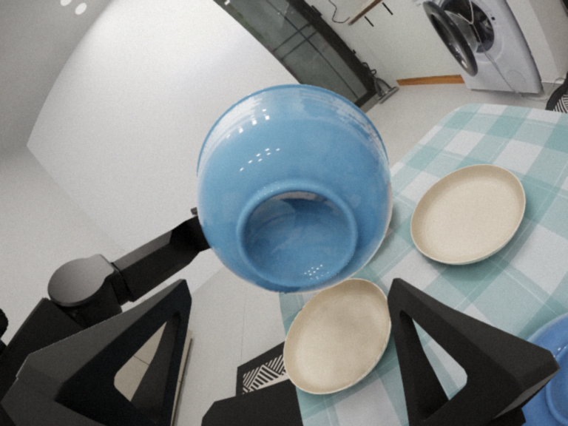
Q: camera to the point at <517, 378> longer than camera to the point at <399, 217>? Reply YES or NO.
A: NO
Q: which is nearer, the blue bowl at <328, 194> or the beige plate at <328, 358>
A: The blue bowl
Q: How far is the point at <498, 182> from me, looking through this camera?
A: 32.2 cm
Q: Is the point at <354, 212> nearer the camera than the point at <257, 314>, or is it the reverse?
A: The point at <354, 212>
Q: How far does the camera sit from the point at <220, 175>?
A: 14.1 cm
